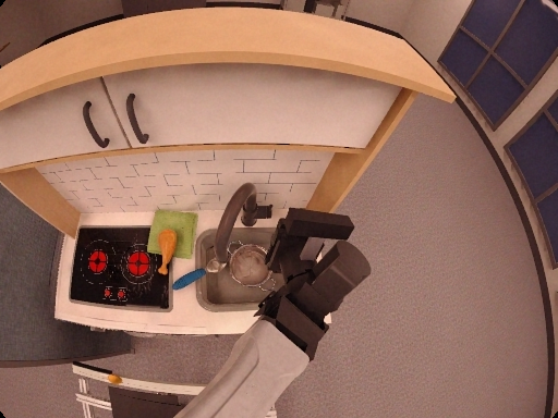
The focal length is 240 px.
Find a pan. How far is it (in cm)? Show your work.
Position in the image: (239, 263)
Edge pixels: (245, 286), (257, 245)
Size in pixels = √((257 − 245)² + (286 − 245)²) = 43 px
Actual size ≈ 10.1 cm
Depth = focal length × actual size ÷ size in pixels = 240 × 10.1 ÷ 43 = 56.4 cm
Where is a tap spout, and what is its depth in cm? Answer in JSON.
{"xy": [231, 210], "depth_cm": 33.9}
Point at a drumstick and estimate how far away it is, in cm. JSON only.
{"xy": [167, 236], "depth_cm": 44.9}
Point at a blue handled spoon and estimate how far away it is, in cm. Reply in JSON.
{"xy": [181, 282], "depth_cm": 43.9}
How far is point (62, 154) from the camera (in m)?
0.215
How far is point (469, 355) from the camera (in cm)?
100.6
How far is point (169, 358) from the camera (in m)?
0.857
